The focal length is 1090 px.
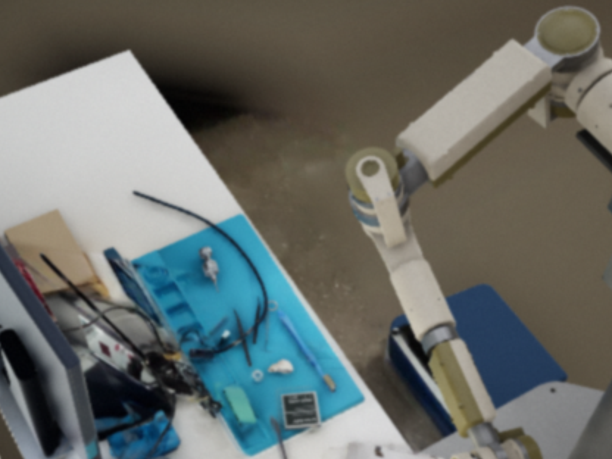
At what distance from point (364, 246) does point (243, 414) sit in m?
1.28

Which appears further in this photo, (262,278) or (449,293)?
(449,293)

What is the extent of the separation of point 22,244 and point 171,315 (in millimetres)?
298

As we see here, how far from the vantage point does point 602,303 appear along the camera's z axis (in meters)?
2.87

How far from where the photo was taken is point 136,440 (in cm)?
164.7

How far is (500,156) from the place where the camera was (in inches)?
124.57

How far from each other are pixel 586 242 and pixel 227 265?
4.632 feet

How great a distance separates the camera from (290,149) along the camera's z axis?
10.286 ft

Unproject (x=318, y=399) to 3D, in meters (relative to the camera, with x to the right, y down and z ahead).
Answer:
(0.020, 0.271, 1.749)

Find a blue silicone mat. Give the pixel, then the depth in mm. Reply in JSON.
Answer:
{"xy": [237, 369], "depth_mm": 1772}

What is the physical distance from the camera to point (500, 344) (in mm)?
2667

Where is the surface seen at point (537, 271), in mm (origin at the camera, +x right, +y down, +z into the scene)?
(610, 111, 2922)

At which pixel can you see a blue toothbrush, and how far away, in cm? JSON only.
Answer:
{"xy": [284, 321], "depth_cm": 182.4}

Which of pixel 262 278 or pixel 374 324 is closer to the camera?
pixel 262 278

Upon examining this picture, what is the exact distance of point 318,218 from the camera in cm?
298.7

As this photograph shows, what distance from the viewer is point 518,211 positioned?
9.989 feet

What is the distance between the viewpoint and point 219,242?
192.8 centimetres

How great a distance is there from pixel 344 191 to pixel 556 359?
731 millimetres

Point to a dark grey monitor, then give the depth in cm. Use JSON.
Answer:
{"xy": [59, 390], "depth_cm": 146.5}

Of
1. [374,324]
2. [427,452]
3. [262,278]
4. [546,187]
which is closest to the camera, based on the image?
[262,278]
